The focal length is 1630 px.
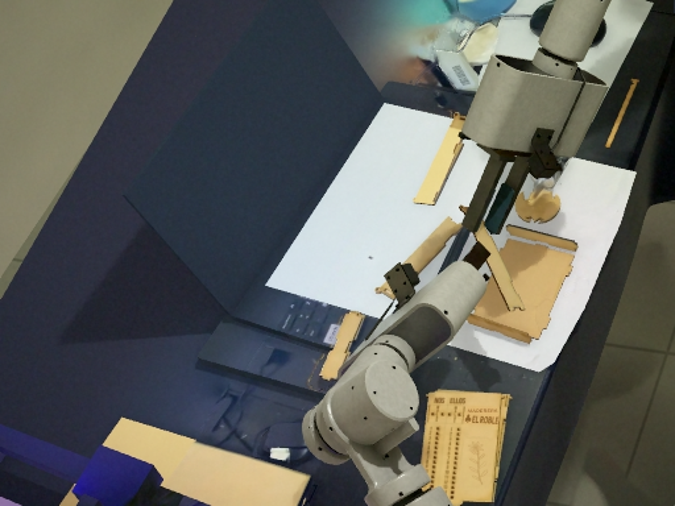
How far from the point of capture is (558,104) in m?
1.704

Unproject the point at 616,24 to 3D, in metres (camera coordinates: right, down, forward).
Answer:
(0.358, -0.293, 2.086)

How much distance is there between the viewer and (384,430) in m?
1.433

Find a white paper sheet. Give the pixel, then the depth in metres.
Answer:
(592, 202), 1.942 metres

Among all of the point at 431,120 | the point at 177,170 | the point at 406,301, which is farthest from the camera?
the point at 431,120

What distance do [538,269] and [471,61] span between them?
336 mm

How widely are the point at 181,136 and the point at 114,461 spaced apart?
371 mm

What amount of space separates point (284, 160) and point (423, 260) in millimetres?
210

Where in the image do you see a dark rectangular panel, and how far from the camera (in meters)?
(237,179), 1.905 meters

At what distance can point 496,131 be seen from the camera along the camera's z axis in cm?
167.0

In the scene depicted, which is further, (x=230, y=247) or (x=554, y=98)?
(x=230, y=247)

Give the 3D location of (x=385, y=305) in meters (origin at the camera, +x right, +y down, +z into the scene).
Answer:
(0.056, 0.060, 1.890)

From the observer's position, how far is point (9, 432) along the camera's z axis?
184.6 centimetres

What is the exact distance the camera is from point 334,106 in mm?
2005

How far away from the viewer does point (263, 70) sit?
1908mm

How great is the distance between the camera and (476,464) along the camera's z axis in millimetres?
1775

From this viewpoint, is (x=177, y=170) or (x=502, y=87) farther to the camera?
(x=177, y=170)

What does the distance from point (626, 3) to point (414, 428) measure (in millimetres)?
883

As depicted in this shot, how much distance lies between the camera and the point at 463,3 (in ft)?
7.081
